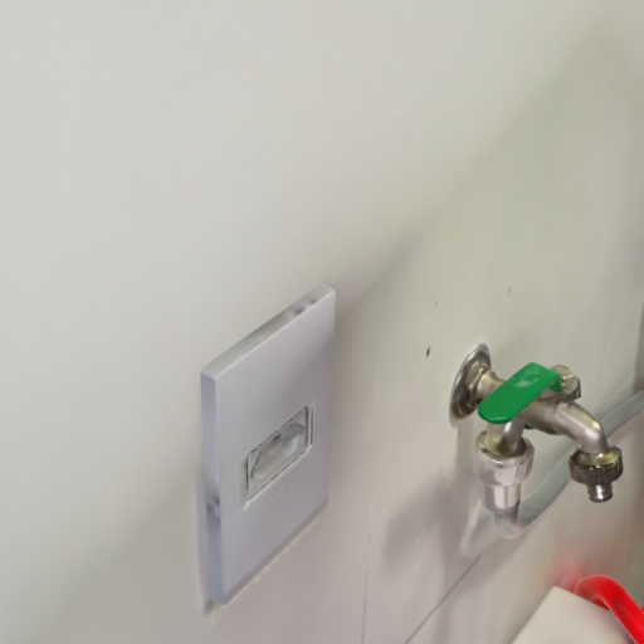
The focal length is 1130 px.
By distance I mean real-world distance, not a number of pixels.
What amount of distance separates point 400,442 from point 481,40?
0.210 m

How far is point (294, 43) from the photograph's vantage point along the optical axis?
40.1 cm

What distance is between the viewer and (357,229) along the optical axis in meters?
0.484

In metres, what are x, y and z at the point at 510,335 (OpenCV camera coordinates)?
(0.114, 0.008, 0.686)

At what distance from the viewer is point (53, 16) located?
11.99 inches

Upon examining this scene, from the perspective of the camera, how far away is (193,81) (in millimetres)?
361

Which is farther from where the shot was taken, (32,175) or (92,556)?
(92,556)

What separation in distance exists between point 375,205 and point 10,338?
0.203 m

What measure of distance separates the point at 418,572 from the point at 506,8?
1.113 feet

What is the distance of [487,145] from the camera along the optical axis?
0.567 metres

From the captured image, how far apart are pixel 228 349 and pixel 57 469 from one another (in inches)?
3.46

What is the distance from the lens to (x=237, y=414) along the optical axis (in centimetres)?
43.6

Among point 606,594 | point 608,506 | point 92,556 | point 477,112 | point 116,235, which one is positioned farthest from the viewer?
point 608,506

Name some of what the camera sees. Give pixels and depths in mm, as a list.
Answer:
- hose connector (505, 483): 658 mm
- white wall socket (252, 516): 473 mm
- metal wall tap (541, 414): 618 mm
- grey hose (517, 525): 698 mm
- green tap lever (531, 381): 572 mm

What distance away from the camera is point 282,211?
0.430m

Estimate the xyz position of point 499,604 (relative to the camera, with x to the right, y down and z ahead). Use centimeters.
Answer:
(13.6, 21.5, 86.5)

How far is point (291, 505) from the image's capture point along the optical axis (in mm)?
500

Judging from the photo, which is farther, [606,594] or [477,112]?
[606,594]
